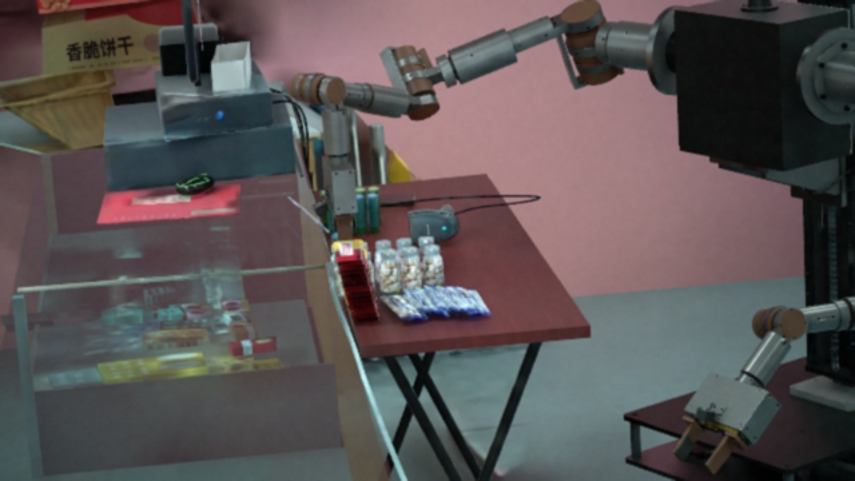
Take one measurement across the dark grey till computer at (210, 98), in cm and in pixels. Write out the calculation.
Actual size ≈ 24.0 cm
Endpoints: (157, 106), (269, 90)
Apparent size = √((269 − 157)² + (106 − 90)²) = 113 px
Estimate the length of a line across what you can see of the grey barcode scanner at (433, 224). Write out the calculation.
Actual size ≈ 9.9 cm
Endpoints: (409, 229), (458, 220)
Apparent size = √((458 − 409)² + (229 − 220)²) = 50 px
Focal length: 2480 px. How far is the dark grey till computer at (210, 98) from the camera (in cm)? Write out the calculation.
Distance from the camera = focal length × actual size / apparent size = 2480 × 24.0 / 113 = 526.7 cm
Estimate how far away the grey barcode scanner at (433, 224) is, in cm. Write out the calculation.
Distance from the camera = focal length × actual size / apparent size = 2480 × 9.9 / 50 = 491.0 cm
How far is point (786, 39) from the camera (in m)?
4.514
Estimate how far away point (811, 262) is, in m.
4.932
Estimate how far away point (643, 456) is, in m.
4.962
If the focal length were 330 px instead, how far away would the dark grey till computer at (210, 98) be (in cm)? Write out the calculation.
Distance from the camera = focal length × actual size / apparent size = 330 × 24.0 / 113 = 70.1 cm
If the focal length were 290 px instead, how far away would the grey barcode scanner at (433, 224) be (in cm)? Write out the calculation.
Distance from the camera = focal length × actual size / apparent size = 290 × 9.9 / 50 = 57.4 cm
